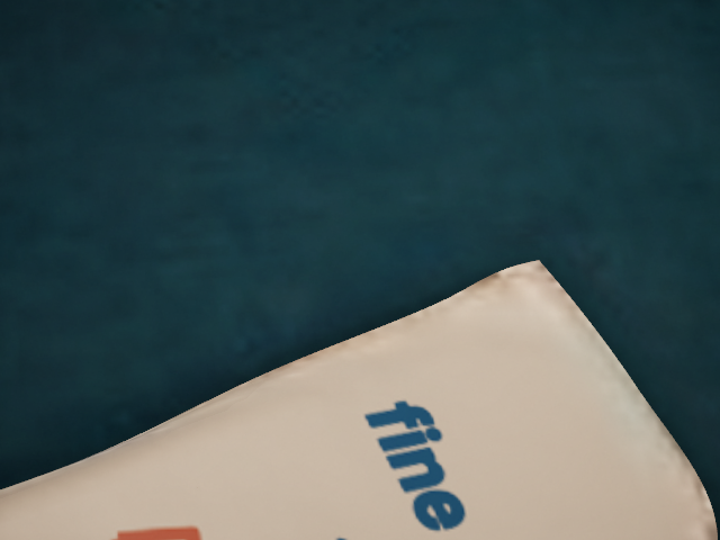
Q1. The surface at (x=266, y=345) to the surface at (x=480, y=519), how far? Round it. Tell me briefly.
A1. Best guess: 8 cm.

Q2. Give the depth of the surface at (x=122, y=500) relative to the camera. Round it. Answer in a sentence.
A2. The depth is 46 cm.

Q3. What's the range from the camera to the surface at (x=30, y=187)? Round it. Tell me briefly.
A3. Somewhere near 54 cm.

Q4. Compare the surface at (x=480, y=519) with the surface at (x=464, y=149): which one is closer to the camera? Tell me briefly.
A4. The surface at (x=480, y=519), by the look of it.

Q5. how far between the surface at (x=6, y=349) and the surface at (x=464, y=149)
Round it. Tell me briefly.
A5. About 13 cm apart.

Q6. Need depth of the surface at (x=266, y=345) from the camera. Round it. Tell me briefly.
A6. 52 cm or so.

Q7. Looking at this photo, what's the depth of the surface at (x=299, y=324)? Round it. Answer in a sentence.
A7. The surface at (x=299, y=324) sits about 53 cm away.

